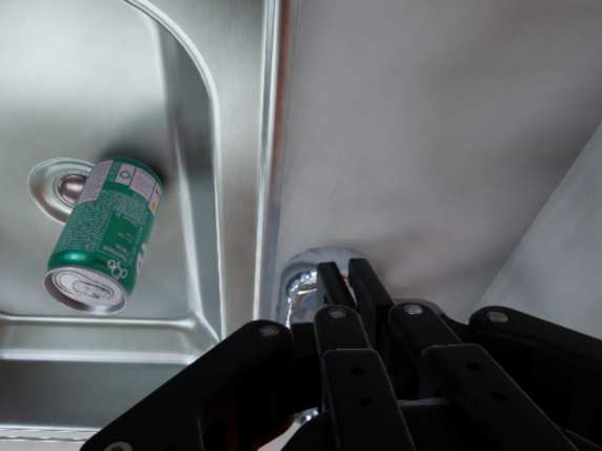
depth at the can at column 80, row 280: 29.5 cm
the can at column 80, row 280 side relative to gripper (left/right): left
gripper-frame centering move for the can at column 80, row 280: 13.7 cm to the left, 5.3 cm down
